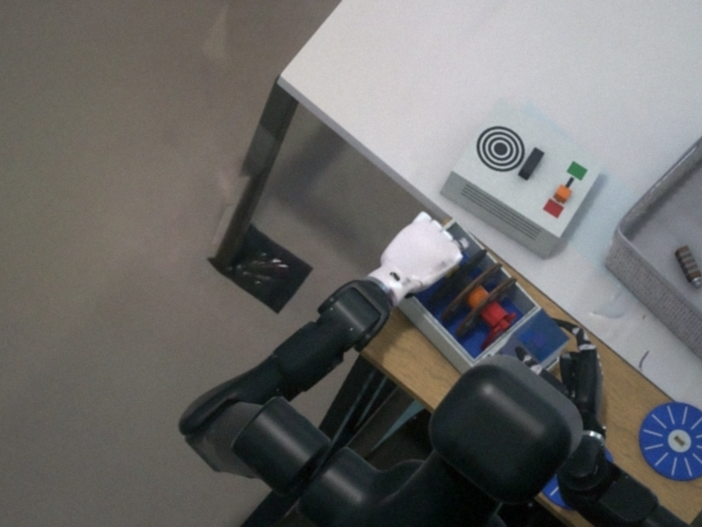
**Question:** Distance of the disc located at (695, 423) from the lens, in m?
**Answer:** approximately 4.57 m

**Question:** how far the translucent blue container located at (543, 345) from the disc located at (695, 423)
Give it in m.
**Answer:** approximately 0.28 m

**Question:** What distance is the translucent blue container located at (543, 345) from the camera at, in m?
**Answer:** approximately 4.44 m

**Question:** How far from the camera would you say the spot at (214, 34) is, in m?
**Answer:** approximately 5.51 m

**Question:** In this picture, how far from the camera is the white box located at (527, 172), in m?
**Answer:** approximately 4.56 m

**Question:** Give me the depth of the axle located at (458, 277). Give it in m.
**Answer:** approximately 4.50 m

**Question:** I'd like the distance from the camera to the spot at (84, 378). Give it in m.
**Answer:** approximately 5.24 m

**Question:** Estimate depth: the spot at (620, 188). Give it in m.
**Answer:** approximately 4.69 m

